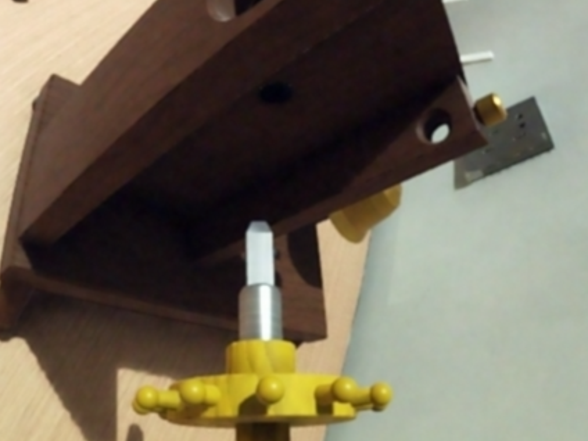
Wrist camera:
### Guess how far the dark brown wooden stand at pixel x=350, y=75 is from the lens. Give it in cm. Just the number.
13.7

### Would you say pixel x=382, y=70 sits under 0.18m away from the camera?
yes

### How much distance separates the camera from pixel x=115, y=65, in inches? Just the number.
4.7

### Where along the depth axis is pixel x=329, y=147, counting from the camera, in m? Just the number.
0.166

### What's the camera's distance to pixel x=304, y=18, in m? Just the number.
0.077

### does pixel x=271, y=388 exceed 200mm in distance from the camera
no

